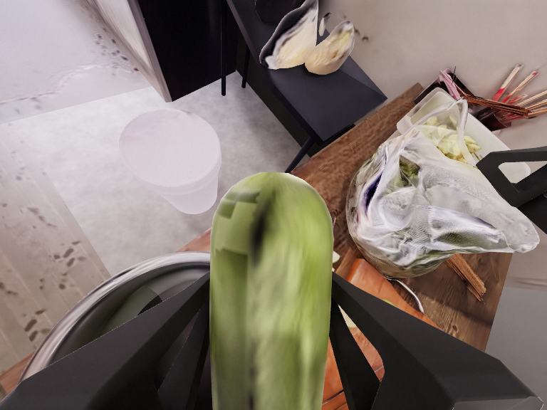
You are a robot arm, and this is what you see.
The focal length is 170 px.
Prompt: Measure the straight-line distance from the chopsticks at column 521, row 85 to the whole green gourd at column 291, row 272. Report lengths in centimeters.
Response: 91.6

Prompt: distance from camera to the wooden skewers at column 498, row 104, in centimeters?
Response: 50.5

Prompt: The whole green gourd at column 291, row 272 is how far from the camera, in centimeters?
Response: 6.2

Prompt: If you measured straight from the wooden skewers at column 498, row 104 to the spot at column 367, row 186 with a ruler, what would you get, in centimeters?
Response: 58.0

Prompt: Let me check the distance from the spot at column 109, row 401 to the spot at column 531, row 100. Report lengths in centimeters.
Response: 98.9

